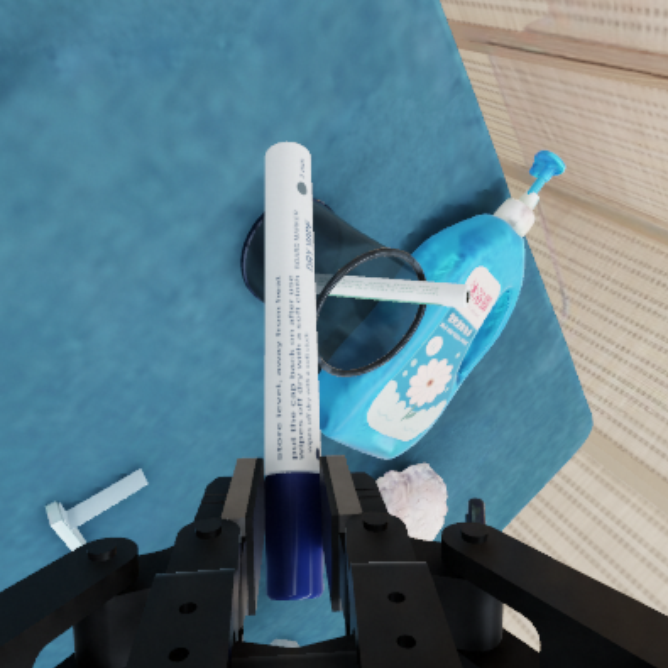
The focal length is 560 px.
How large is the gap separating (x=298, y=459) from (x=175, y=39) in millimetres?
248

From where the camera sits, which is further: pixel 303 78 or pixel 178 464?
pixel 178 464

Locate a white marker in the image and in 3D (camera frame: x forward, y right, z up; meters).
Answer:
[288, 190], at (0.179, -0.015, 0.046)

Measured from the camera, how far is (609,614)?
0.275 feet

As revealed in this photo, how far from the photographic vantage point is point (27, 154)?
0.28m

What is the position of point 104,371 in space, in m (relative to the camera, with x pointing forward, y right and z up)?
(0.373, -0.153, -0.025)

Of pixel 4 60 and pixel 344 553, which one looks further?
pixel 4 60

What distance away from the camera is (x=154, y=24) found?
0.28 m

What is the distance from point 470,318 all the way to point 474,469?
380mm

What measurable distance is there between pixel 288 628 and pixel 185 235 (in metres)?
0.57

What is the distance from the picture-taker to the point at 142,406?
1.333 feet

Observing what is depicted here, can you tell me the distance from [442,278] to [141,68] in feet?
0.84

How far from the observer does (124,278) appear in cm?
34.7

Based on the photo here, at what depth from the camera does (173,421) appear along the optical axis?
1.410 feet

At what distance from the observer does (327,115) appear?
366mm

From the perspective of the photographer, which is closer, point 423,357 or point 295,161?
point 295,161

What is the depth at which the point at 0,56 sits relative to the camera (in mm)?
256

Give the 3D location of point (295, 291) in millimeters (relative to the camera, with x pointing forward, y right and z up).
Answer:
(167, -12, 13)
